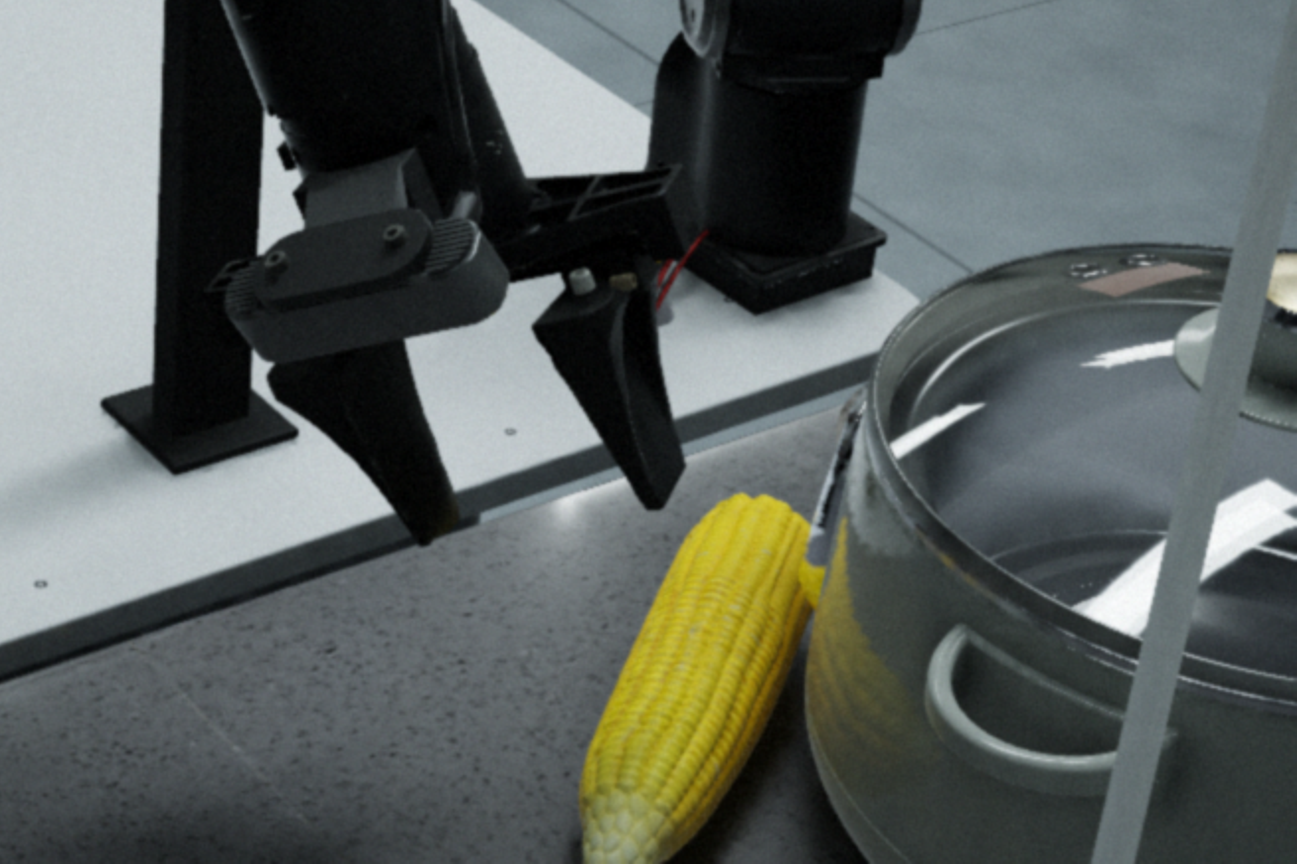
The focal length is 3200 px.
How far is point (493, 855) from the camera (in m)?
0.944
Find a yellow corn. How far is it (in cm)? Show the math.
Position in the image: (720, 615)
Edges: (628, 657), (768, 721)
Apparent size = √((768 - 628)² + (721 - 657)²) = 154 px
Physical size ≈ 4.6 cm
Depth = focal length · physical size / apparent size = 3200 · 4.6 / 154 = 95.6 cm
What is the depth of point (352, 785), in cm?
96.6
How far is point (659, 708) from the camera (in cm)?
93.8
